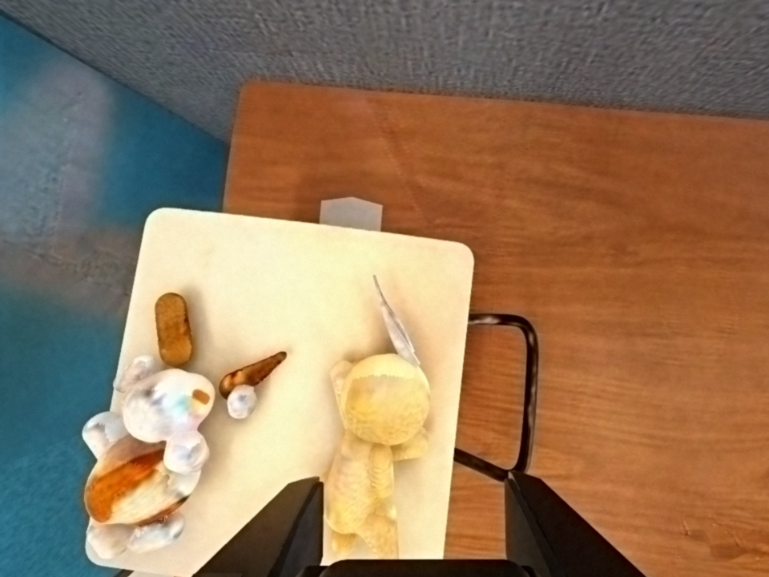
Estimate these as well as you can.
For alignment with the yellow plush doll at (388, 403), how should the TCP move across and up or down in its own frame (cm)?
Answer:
Left: 0.8cm; up: 2.7cm
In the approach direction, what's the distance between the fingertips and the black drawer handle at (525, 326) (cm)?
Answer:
9.5cm
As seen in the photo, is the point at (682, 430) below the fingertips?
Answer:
No
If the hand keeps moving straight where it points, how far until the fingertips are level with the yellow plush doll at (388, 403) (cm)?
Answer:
0.7cm
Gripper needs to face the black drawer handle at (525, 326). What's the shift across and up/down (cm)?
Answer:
Right: 7.0cm; up: 3.7cm
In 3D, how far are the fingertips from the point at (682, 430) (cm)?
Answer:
25.0cm
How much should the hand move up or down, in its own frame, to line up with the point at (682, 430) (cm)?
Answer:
Down: 4.7cm
